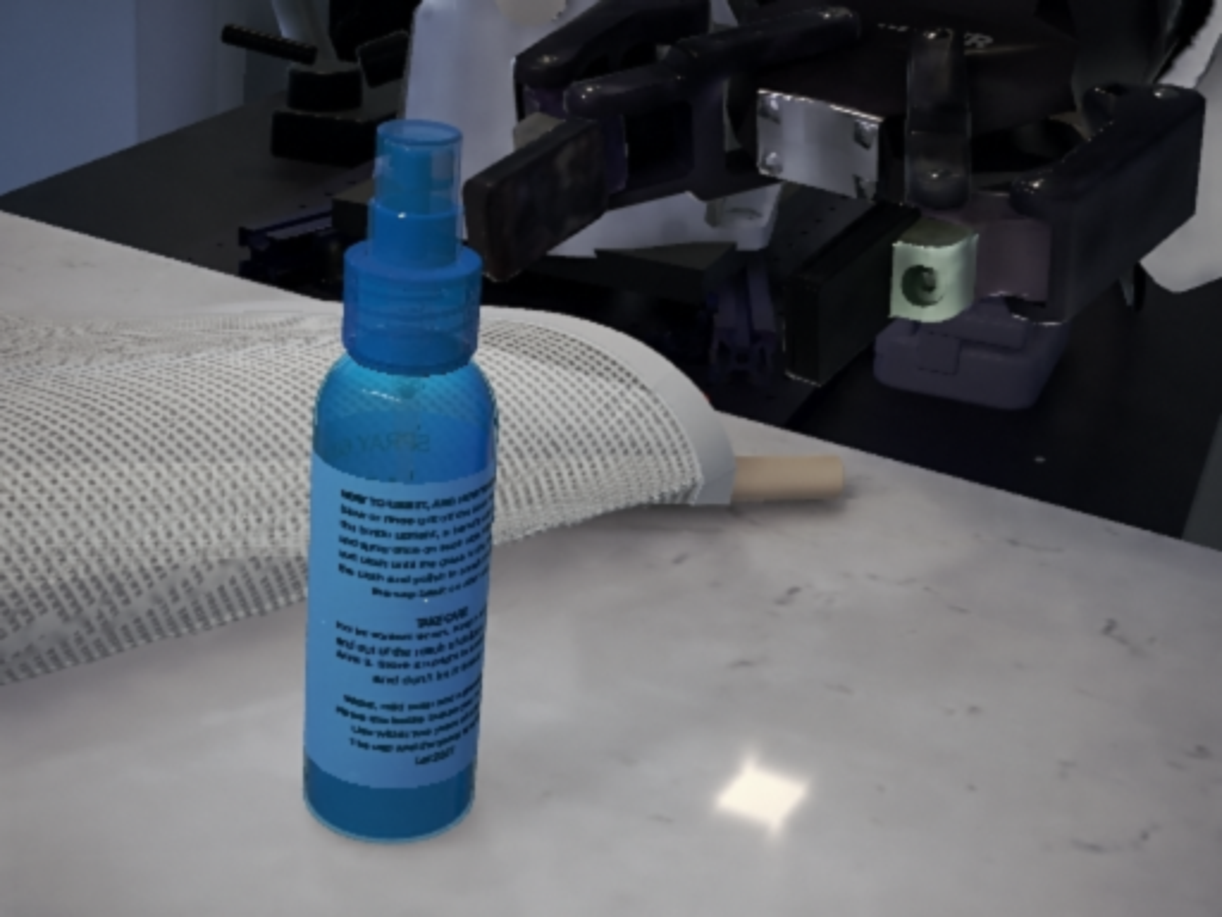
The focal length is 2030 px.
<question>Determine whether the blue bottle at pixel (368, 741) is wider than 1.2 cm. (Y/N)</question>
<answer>Y</answer>
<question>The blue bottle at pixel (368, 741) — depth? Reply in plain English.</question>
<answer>It's 34.8 cm away.</answer>
